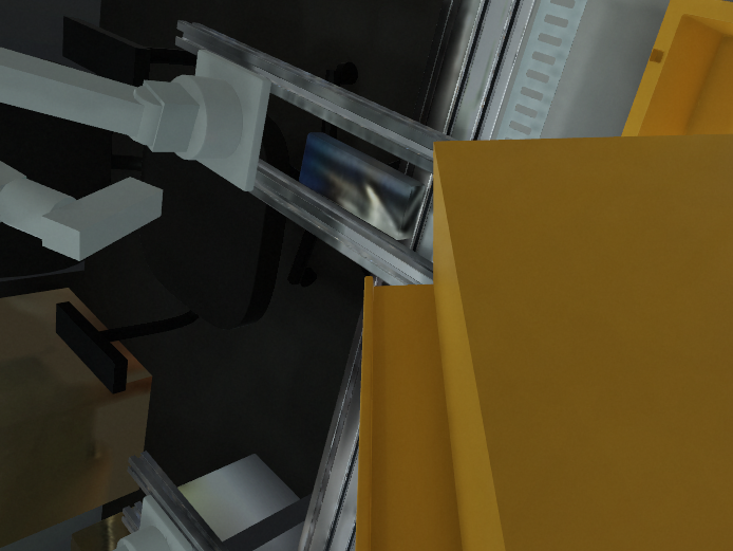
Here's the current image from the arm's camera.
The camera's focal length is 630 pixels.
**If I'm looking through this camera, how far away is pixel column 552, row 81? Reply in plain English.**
Looks like 18.6 in.

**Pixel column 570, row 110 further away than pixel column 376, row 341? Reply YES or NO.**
YES

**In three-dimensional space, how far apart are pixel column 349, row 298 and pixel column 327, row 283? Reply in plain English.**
Looks like 3.7 in.

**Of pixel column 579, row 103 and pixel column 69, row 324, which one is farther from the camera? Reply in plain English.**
Farther: pixel column 69, row 324

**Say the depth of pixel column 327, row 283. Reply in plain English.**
73.0 in, roughly.

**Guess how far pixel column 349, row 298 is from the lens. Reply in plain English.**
The depth is 70.9 in.

